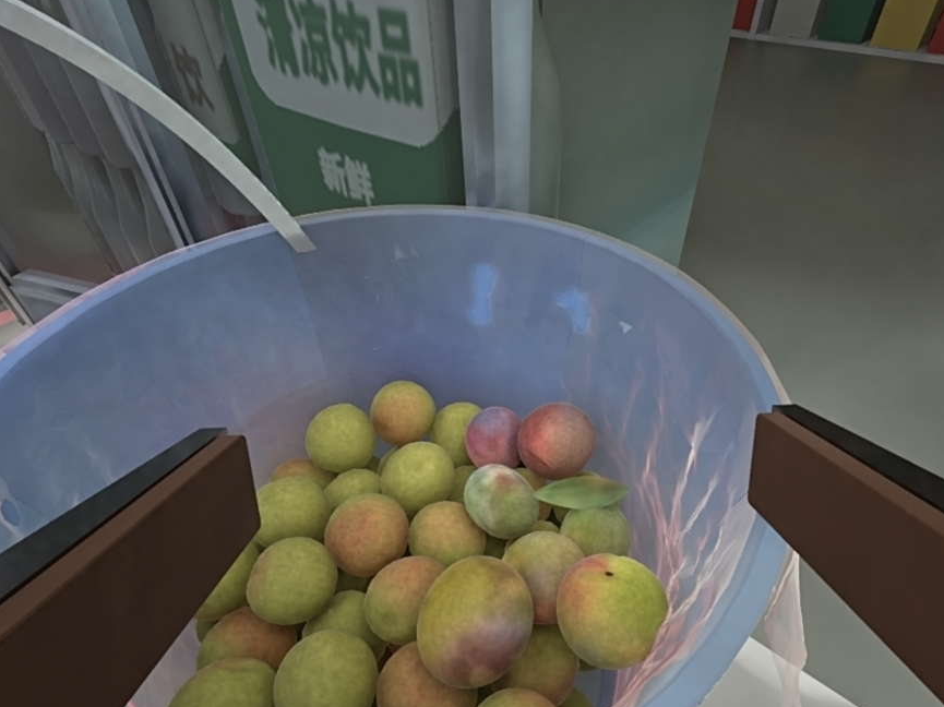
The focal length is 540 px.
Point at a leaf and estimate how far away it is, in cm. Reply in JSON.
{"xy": [610, 492], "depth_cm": 31.0}
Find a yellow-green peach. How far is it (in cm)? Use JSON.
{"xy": [477, 596], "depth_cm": 23.7}
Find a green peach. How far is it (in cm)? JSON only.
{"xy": [628, 603], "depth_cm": 23.1}
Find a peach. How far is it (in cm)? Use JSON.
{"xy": [366, 518], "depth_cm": 30.8}
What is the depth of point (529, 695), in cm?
24.8
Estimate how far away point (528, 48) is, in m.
0.306
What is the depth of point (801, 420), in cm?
7.5
